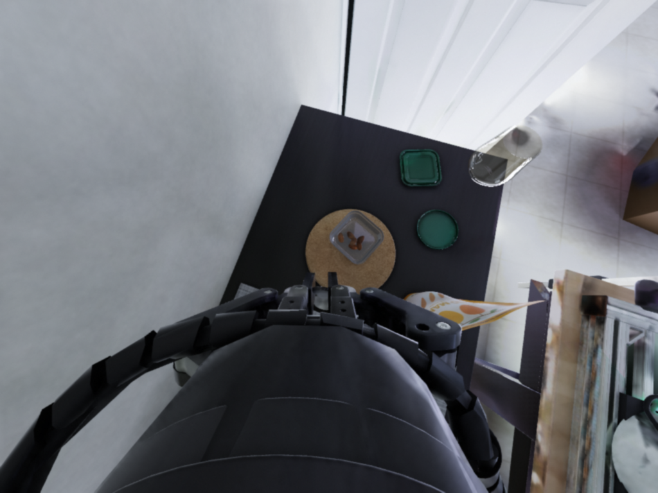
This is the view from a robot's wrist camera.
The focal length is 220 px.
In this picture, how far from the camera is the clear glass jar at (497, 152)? About 394 millimetres.
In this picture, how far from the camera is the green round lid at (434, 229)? About 460 millimetres.
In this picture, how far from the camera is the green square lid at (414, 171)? About 485 millimetres.
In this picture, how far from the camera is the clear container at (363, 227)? About 452 millimetres.
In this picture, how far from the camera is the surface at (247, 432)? About 28 millimetres.
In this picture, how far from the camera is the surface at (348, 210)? About 461 millimetres.
